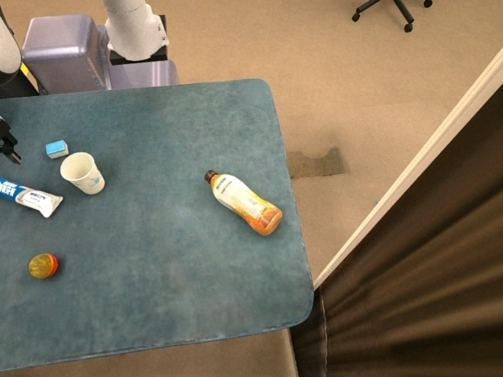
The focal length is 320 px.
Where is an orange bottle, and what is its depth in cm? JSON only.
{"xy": [227, 185], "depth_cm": 70.4}
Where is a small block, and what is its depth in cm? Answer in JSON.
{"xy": [57, 150], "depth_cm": 80.0}
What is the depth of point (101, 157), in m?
0.817
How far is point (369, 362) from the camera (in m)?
0.418
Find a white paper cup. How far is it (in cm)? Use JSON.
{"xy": [84, 169], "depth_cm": 76.2}
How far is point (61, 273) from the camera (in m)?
0.673
